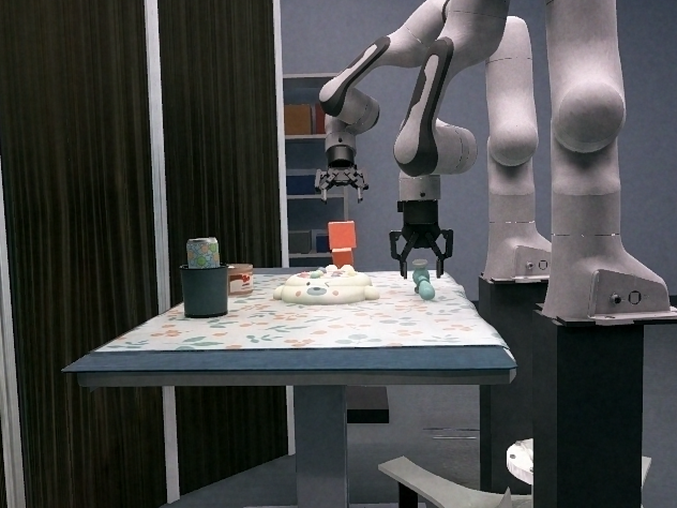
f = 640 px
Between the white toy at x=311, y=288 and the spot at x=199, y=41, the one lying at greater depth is the spot at x=199, y=41.
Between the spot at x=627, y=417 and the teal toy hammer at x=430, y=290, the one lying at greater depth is the teal toy hammer at x=430, y=290.
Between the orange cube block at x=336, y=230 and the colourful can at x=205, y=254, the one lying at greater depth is the orange cube block.
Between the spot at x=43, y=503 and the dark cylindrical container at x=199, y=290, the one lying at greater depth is the spot at x=43, y=503.
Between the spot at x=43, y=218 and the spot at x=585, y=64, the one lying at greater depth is the spot at x=43, y=218.
